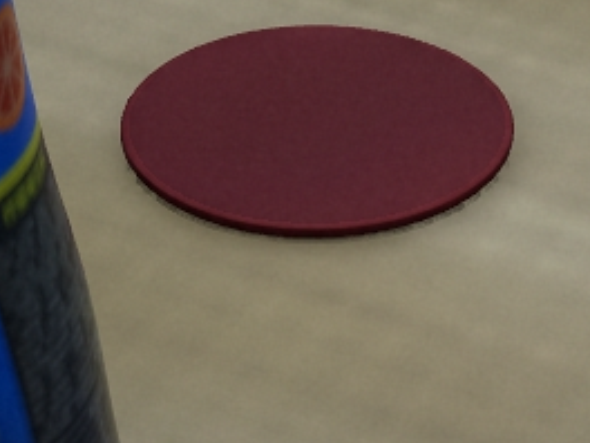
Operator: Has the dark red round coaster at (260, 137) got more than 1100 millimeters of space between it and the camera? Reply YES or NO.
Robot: NO
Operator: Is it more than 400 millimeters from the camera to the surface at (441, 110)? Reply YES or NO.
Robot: YES
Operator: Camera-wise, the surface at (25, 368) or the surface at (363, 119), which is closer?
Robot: The surface at (25, 368)
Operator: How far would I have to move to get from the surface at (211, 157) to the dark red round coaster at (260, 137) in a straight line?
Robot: About 14 millimeters
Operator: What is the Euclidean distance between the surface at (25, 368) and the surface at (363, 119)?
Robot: About 255 millimeters
